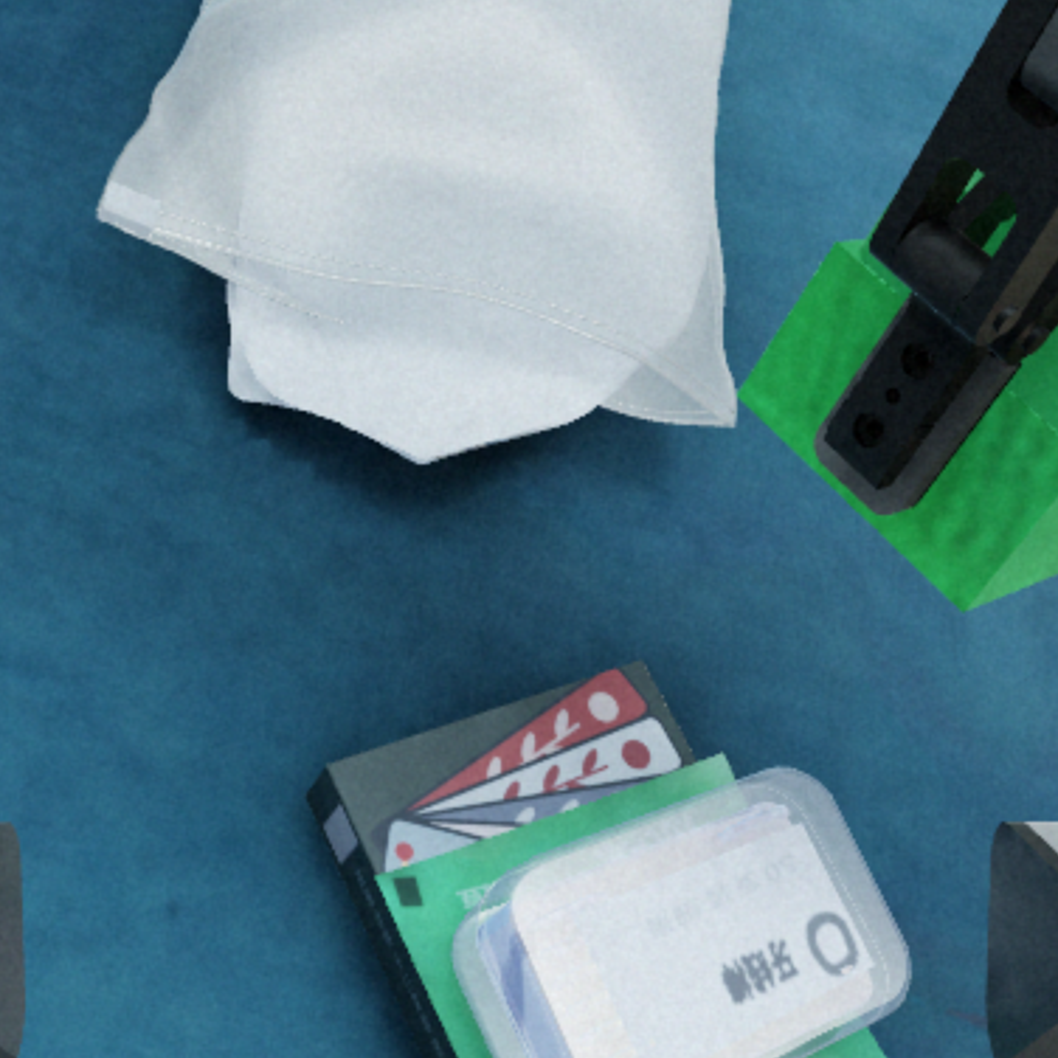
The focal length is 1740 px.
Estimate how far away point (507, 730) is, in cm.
42.3
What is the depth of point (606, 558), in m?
0.487
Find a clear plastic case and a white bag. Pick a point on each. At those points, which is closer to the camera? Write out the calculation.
Clear plastic case: at (595, 929), depth ≈ 35.6 cm
White bag: at (375, 111), depth ≈ 47.3 cm
Depths: 35.6 < 47.3
Closer: clear plastic case
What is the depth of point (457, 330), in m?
0.469
